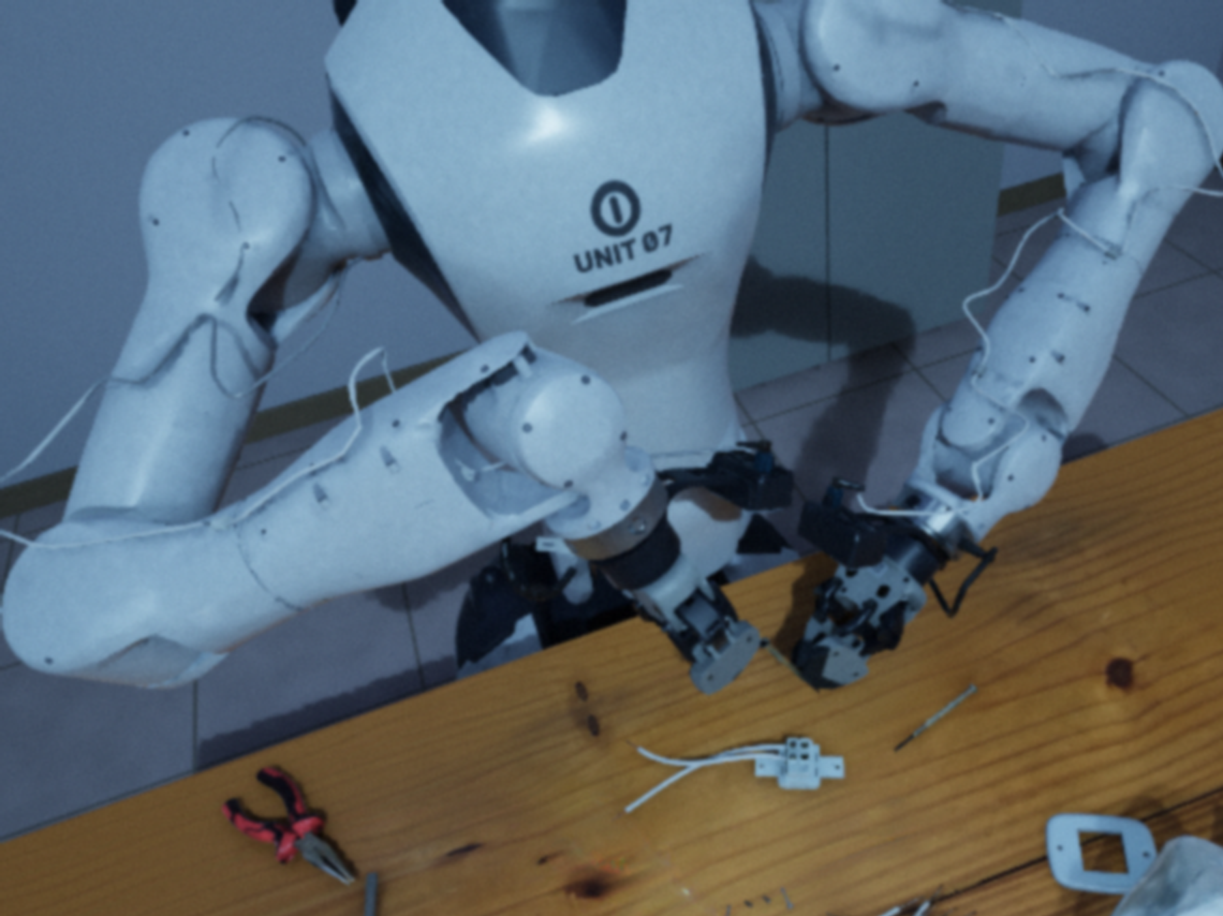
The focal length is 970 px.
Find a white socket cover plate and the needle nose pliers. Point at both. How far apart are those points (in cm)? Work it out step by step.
White socket cover plate: at (1071, 824), depth ≈ 80.0 cm
Needle nose pliers: at (312, 846), depth ≈ 85.0 cm
Difference in the image plane ≈ 64.8 cm
Depth difference = 85.0 − 80.0 = 5.0 cm
Total distance = √(difference in the image plane² + depth difference²) = √(64.8² + 5.0²) = 65.0 cm
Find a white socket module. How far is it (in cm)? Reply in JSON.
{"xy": [794, 760], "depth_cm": 84.6}
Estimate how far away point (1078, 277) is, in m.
0.81
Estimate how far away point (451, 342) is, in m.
2.59
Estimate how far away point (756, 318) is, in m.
2.29
